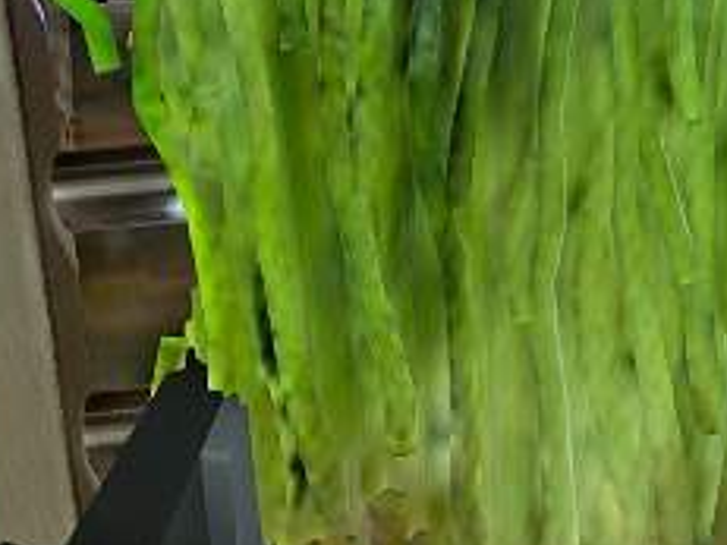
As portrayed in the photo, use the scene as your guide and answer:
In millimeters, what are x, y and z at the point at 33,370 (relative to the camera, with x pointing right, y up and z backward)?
(-77, -23, -371)

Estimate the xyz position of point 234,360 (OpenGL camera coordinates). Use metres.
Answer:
(-0.014, -0.010, -0.168)

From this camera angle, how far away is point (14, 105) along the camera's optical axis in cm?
36.6

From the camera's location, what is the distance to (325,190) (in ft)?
0.540

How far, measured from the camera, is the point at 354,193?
158mm

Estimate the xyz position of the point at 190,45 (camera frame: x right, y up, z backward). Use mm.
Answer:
(-17, 23, -160)

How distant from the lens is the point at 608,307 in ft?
0.527

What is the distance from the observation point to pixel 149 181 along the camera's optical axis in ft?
1.233

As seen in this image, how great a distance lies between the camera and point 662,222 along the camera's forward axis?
15.1 cm

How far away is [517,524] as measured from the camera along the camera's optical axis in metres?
0.164

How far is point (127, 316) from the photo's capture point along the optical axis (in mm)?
1189

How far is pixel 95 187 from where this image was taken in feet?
1.240
